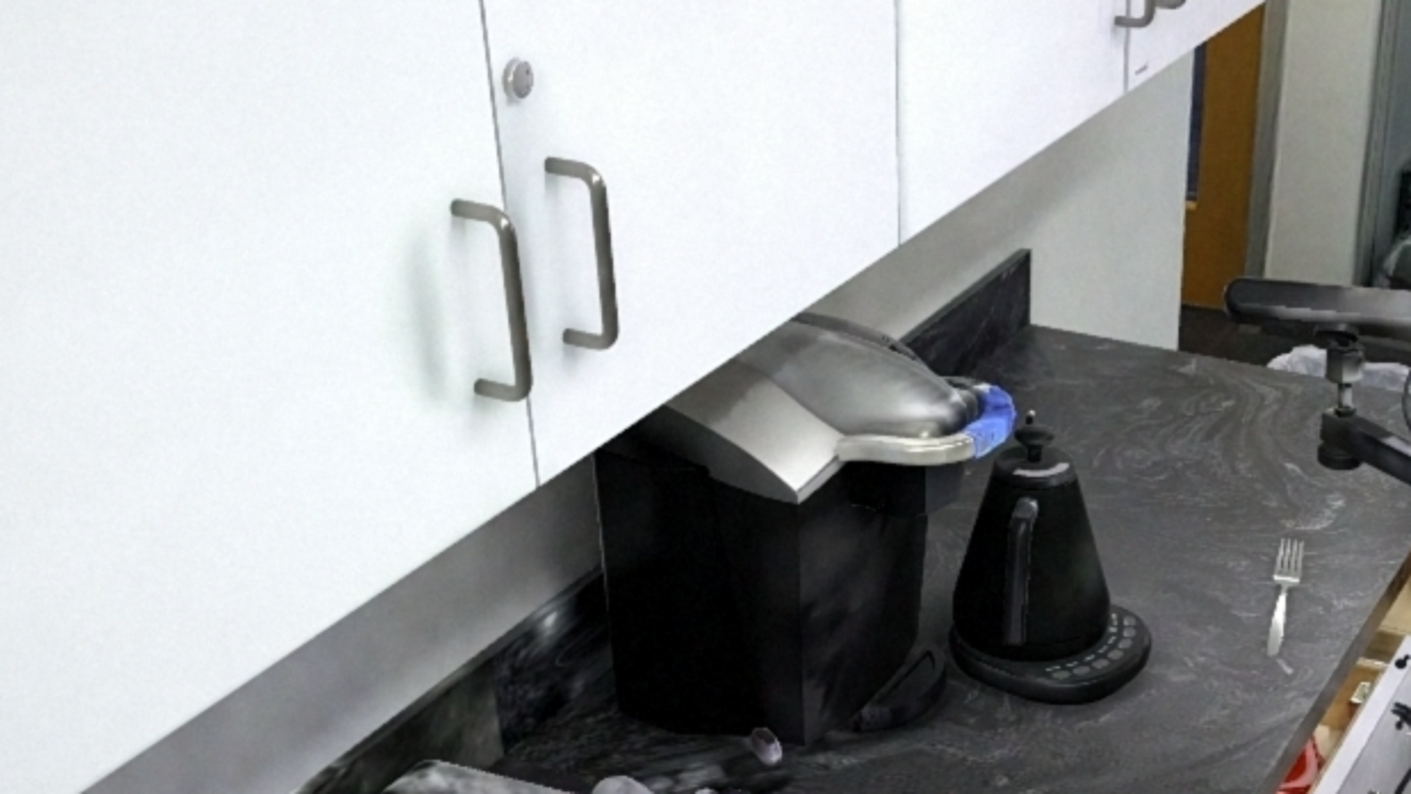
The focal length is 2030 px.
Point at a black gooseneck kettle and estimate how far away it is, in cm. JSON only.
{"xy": [1029, 578], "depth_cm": 180.3}
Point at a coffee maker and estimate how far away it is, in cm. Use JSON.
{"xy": [783, 477], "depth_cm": 161.8}
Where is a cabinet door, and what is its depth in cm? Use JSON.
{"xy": [992, 99], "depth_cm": 163.3}
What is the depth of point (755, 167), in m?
1.33
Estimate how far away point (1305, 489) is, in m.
2.20
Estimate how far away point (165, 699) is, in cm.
95.8
